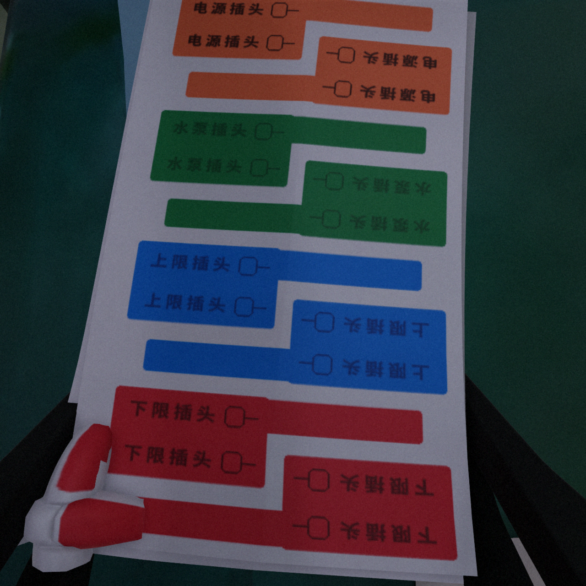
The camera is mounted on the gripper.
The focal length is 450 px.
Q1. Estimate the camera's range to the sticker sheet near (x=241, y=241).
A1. About 10.3 cm.

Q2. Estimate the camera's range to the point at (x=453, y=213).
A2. About 10.5 cm.

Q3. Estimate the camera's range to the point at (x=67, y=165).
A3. About 28.0 cm.

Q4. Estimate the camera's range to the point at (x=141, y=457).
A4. About 9.3 cm.

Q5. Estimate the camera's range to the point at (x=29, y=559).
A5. About 9.9 cm.

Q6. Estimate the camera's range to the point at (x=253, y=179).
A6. About 10.6 cm.

